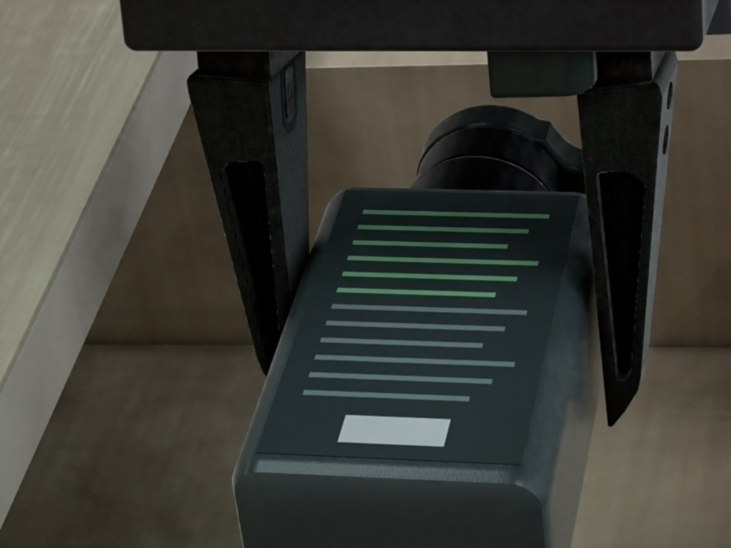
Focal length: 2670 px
**Can you tell how far the surface at (386, 56) is from the camera? Roughly is fine.**
0.71 metres

**Of the surface at (413, 421) and the surface at (139, 473), which one is farther from the camera?**
The surface at (139, 473)

**Which one is farther, camera-wise: the surface at (395, 315) or the surface at (40, 19)?**
The surface at (40, 19)

**How far off is the surface at (611, 70) from whoever took this picture? Roughly is fine.**
0.51 metres

